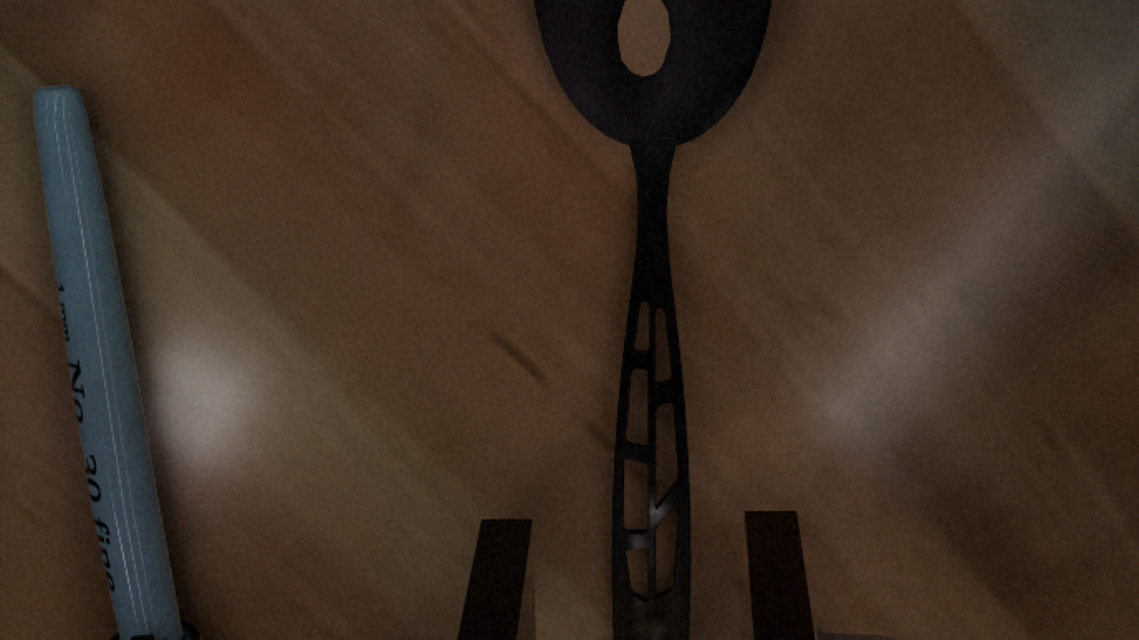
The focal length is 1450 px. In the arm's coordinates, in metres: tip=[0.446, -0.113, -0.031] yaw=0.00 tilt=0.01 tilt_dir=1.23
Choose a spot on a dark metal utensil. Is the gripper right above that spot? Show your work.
Dark metal utensil: pixel (704, 68)
Spot straight below the gripper: (638, 456)
Offset right in the image ≈ 0.009 m
Offset up in the image ≈ 0.062 m
Image right, in the arm's axes = (cos(yaw), sin(yaw)) = (cos(0.00), sin(0.00)) = (1.000, 0.000)
Image up, in the arm's axes = (-sin(yaw), cos(yaw)) = (0.000, 1.000)
Move = offset right × image right + offset up × image up = 0.009 × (1.000, 0.000) + 0.062 × (0.000, 1.000) = (0.009, 0.062) m
New position = tip + move = (0.446, -0.113) + (0.009, 0.062) = (0.455, -0.051) m
Distance to move = √(0.009² + 0.062²) = 0.063 m
Lined up (within 0.02 m)? 0.063 ≥ 0.02, so no
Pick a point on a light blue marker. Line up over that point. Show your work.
Light blue marker: pixel (121, 480)
Spot straight below the gripper: (638, 456)
Offset right in the image ≈ -0.081 m
Offset up in the image ≈ 0.002 m
Image right, in the arm's axes = (cos(yaw), sin(yaw)) = (cos(0.00), sin(0.00)) = (1.000, 0.000)
Image up, in the arm's axes = (-sin(yaw), cos(yaw)) = (0.000, 1.000)
Move = offset right × image right + offset up × image up = -0.081 × (1.000, 0.000) + 0.002 × (0.000, 1.000) = (-0.081, 0.002) m
New position = tip + move = (0.446, -0.113) + (-0.081, 0.002) = (0.365, -0.111) m
Distance to move = √((-0.081)² + 0.002²) = 0.081 m
Lined up before the move (within 0.02 m)? 0.081 ≥ 0.02, so no
